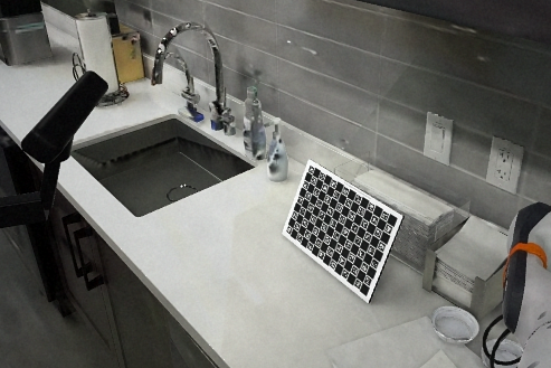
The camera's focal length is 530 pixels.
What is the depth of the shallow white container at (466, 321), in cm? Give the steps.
Real size ≈ 9.0 cm
Edge pixels: (432, 314), (475, 336)
Apparent size = √((475 - 432)² + (336 - 314)²) = 48 px
Depth = focal length × real size / apparent size = 530 × 9.0 / 48 = 99.4 cm
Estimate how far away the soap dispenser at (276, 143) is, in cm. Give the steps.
Real size ≈ 19.6 cm
Edge pixels: (274, 117), (279, 182)
Apparent size = √((279 - 274)² + (182 - 117)²) = 65 px
Depth = focal length × real size / apparent size = 530 × 19.6 / 65 = 159.8 cm
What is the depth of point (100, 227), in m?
1.374
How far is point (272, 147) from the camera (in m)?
1.525
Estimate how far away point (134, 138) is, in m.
1.923
